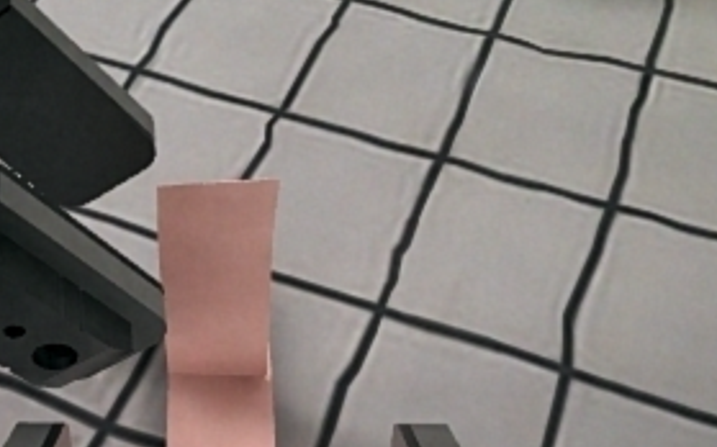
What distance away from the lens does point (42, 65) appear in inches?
6.59

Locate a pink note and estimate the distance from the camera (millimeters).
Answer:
(219, 330), 199 millimeters

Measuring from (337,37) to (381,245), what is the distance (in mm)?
69

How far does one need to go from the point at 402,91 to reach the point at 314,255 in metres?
0.057

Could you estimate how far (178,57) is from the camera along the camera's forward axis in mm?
277

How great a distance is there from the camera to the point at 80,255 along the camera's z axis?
0.146m

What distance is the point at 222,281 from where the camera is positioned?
0.627 feet

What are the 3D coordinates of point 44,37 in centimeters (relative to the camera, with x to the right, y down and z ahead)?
(-4.7, -2.8, 16.5)

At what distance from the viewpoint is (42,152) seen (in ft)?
0.590

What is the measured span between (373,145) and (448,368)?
6.3cm

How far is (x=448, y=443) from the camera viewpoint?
0.476ft

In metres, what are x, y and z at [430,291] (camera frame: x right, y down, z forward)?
(0.014, 0.014, 0.235)

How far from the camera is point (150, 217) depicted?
0.790 ft

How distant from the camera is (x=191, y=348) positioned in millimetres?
202
